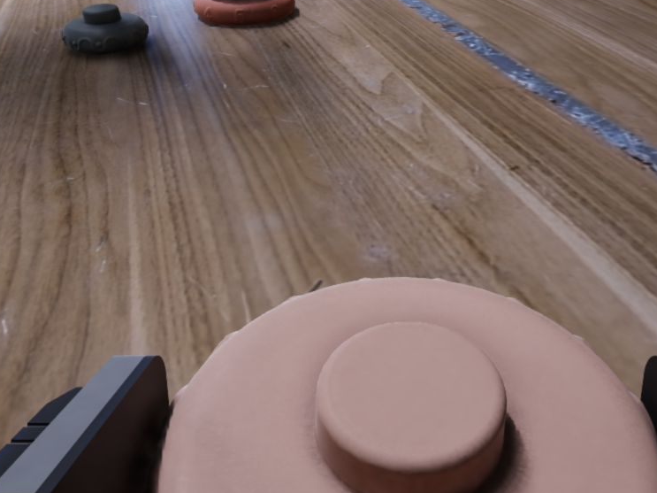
Prompt: depth from camera for the blue grey ring located at (x=117, y=31)
Reply in plain English.
Response: The camera's distance to the blue grey ring located at (x=117, y=31) comes out to 468 mm.

Prompt: Find the distance between the red ring located at (x=214, y=9) and the camera. Reply in plain English.
Response: The depth of the red ring located at (x=214, y=9) is 519 mm.

Prompt: Need depth of point (x=489, y=387) from the camera. Reply in plain English.
Response: The camera's distance to point (x=489, y=387) comes out to 82 mm.

Prompt: Where along the depth axis is point (x=84, y=400), counting from the camera? Reply in plain English.
Response: From where the picture was taken, point (x=84, y=400) is about 85 mm away.

